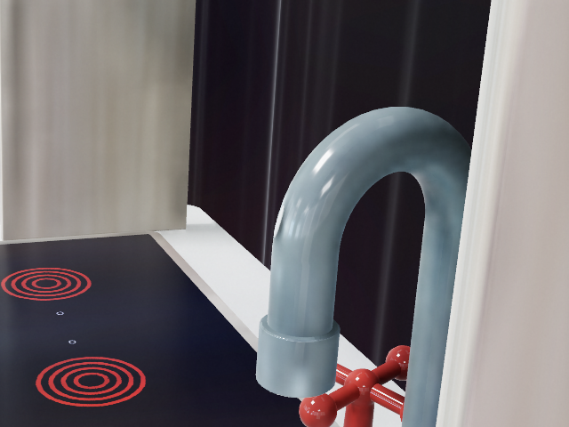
1. Which has the larger distance to the camera, point 139,408 or the faucet @ 348,157?
1. point 139,408 2. the faucet @ 348,157
1.
2. Please estimate how far the faucet @ 348,157 lies from point 453,164.
1. 3.7 cm 2. 6.4 cm 3. 2.1 cm 4. 1.2 cm
1.
3. Taking depth into account, what's the distance between point 52,62 and point 60,412?
1. 17.0 cm 2. 25.8 cm
2.
4. Which is closer to the camera if you compare point 52,62 and point 267,405?
1. point 52,62 2. point 267,405
2.
